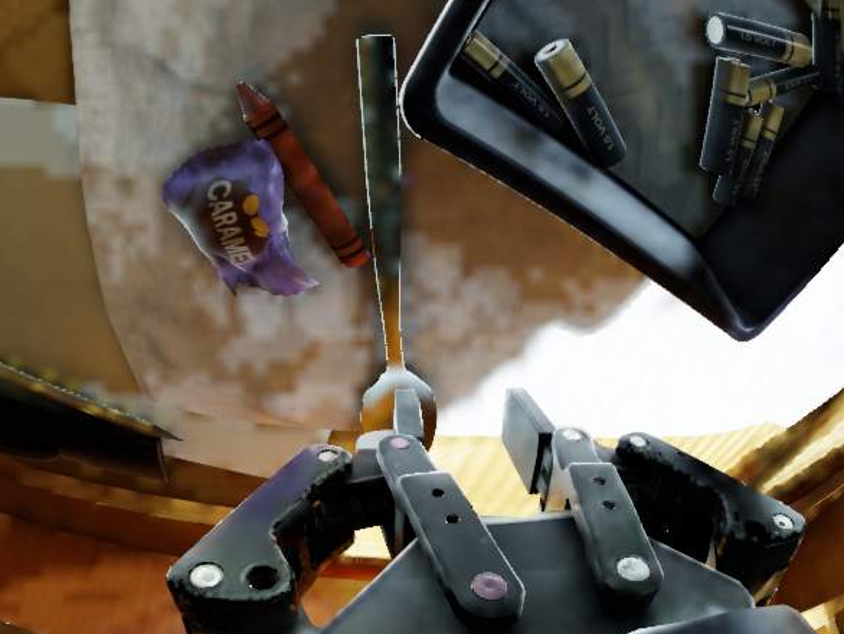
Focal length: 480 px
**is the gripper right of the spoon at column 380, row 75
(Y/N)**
Y

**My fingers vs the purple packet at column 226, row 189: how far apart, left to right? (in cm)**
Probably 8.2 centimeters to the left.

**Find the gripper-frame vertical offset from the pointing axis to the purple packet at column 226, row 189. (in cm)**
It's 8.0 centimeters up.

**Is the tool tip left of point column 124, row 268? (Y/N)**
N

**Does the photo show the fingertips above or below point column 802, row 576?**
The fingertips appear above point column 802, row 576 in the photo.

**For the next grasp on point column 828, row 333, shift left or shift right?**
That's right.

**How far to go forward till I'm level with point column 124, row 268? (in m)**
0.044 meters.

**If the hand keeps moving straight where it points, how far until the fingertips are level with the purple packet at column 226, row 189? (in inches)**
0.6 inches from the fingertips.

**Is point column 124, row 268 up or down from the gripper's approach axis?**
It's up in the gripper's frame.

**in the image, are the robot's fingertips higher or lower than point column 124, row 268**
In the image, the robot's fingertips appear lower than point column 124, row 268.

